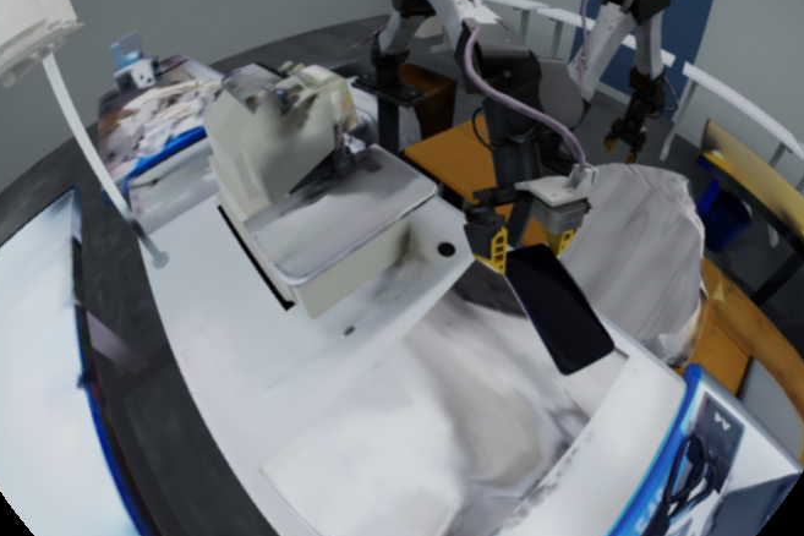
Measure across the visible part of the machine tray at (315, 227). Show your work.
True span ~ 14.9 cm
Opposite edges: (319, 180), (383, 270)
Span in the image = sqrt((383 - 319)**2 + (270 - 180)**2) = 110 px
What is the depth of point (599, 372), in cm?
33.5
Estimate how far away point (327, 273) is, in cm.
36.1
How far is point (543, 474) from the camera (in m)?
0.26
